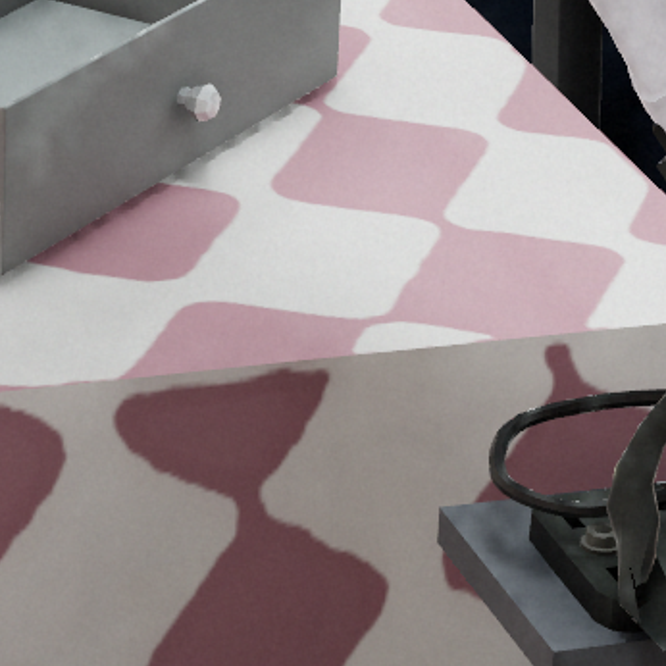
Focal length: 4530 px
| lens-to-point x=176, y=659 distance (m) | 1.52 |
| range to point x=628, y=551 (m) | 1.30 |
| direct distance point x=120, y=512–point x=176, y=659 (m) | 0.06 |
